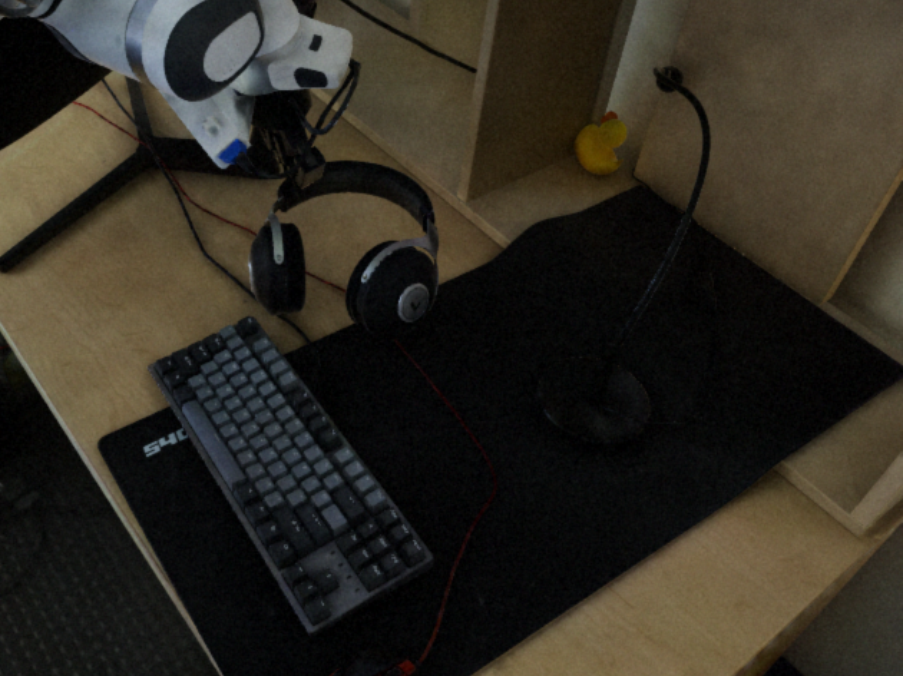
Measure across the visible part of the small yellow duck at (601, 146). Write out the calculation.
True size ~ 7.5 cm
Endpoints: (579, 161), (626, 131)
Apparent size = sqrt((626 - 579)**2 + (161 - 131)**2) = 56 px
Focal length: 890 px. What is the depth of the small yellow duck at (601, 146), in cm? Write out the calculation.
Distance = focal length * true size / apparent size = 890 * 7.5 / 56 = 119.2 cm
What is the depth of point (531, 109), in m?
1.147
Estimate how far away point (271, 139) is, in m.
0.984
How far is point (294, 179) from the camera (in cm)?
100.3
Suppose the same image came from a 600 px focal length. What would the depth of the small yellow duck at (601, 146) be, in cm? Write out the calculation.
Distance = focal length * true size / apparent size = 600 * 7.5 / 56 = 80.4 cm
